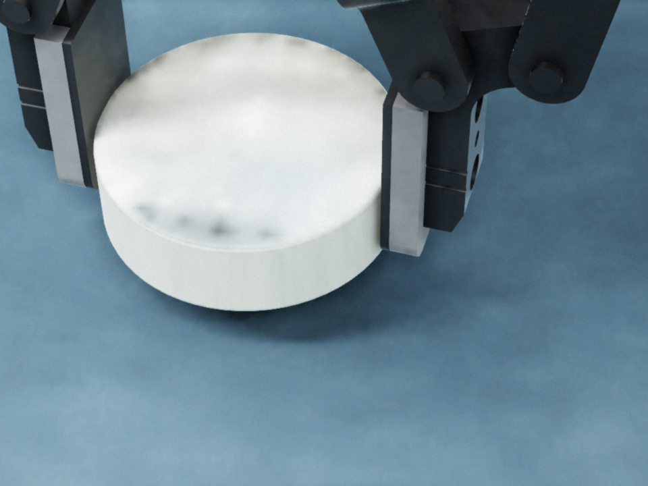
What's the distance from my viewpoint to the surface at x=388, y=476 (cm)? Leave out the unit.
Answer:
31.5
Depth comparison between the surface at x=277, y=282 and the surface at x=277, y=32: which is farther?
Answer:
surface at x=277, y=32
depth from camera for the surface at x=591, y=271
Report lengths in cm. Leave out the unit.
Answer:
34.6
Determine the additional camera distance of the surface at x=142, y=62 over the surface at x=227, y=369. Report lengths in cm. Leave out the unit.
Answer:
5.4
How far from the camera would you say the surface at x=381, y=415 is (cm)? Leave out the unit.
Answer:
32.4
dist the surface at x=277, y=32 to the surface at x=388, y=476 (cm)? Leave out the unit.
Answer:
11.4
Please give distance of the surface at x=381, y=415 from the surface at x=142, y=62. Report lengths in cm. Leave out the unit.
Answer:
10.2
